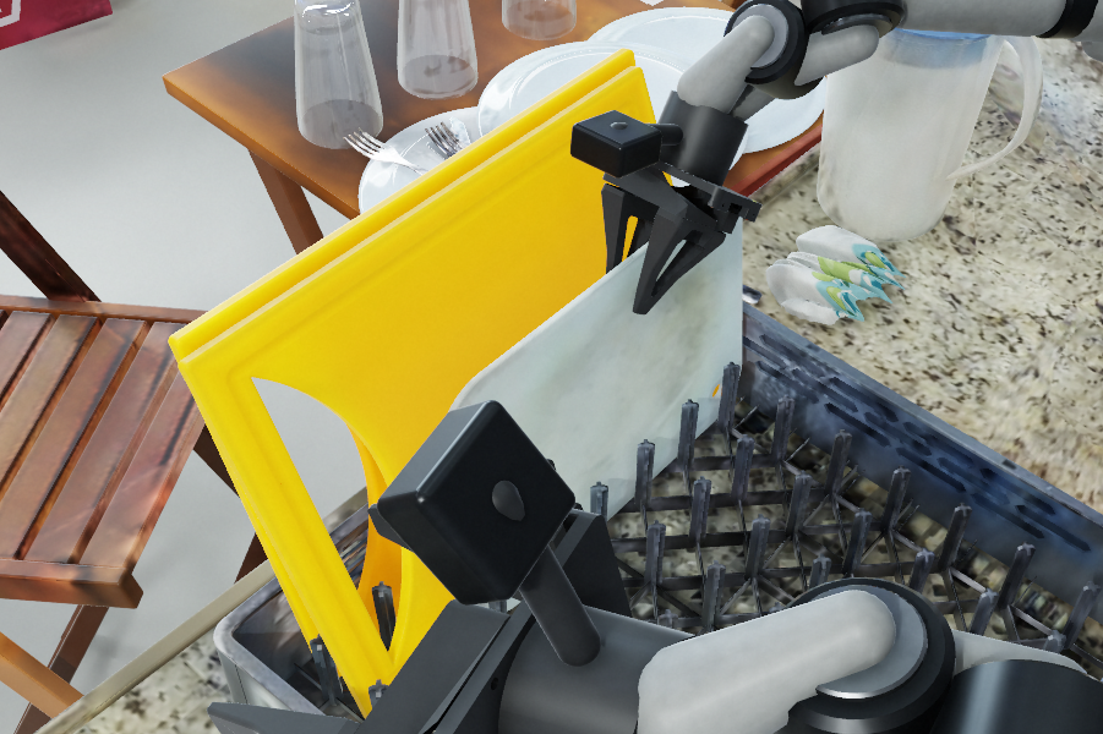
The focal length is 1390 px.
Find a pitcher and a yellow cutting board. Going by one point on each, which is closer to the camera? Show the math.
Pitcher: pixel (871, 154), depth ≈ 127.3 cm
Yellow cutting board: pixel (410, 192), depth ≈ 88.4 cm
Compare the depths: 88.4 < 127.3
Closer: yellow cutting board
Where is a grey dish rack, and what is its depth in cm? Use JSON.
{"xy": [804, 389], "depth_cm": 115.0}
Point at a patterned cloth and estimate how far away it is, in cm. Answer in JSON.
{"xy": [857, 274], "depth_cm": 126.0}
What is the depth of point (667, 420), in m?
1.09
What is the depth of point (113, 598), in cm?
131.0
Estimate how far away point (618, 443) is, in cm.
104.1
